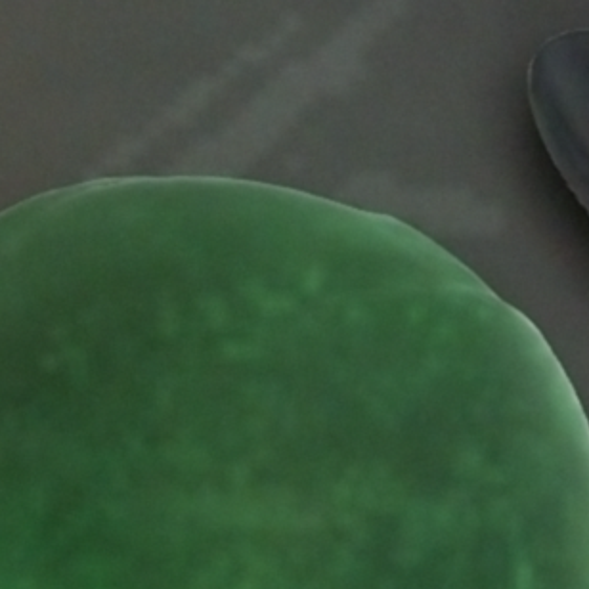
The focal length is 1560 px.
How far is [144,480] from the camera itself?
92 mm

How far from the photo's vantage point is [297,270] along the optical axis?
103 millimetres

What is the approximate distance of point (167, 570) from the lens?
0.09 metres

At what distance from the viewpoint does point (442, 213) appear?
189 mm

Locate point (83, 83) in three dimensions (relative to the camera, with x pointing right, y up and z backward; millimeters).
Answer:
(-27, 27, -201)

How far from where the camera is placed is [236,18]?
0.694 ft

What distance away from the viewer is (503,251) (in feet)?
0.61

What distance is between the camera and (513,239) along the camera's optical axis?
0.611ft

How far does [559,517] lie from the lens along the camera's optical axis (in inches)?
3.97

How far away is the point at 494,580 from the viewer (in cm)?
9.6
